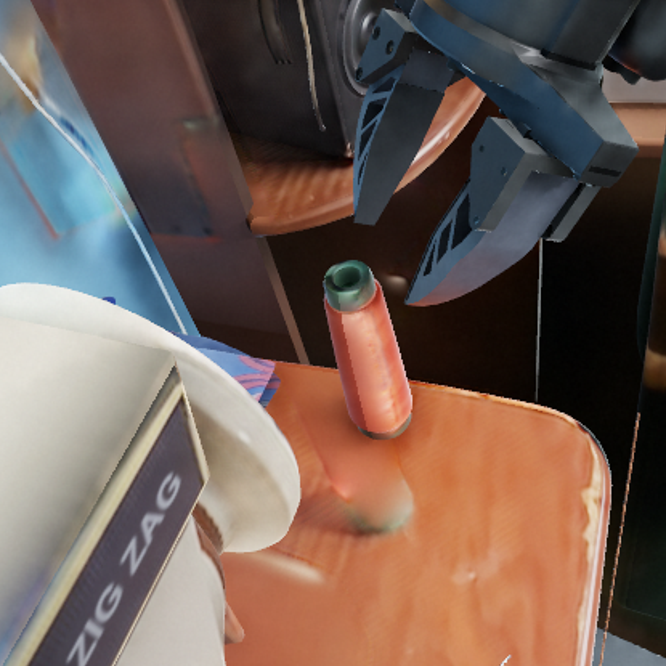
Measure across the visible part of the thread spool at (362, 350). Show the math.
Real span ~ 3.0 cm
Edges: (335, 357), (396, 342)
Span in the image = sqrt((396 - 335)**2 + (357 - 342)**2) = 63 px
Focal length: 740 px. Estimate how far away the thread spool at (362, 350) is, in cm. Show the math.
Distance = focal length * real span / span in the image = 740 * 3.0 / 63 = 35.2 cm
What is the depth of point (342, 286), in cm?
34.5
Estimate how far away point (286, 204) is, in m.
0.667
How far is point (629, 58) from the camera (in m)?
0.280
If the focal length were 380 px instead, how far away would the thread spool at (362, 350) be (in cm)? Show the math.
Distance = focal length * real span / span in the image = 380 * 3.0 / 63 = 18.1 cm
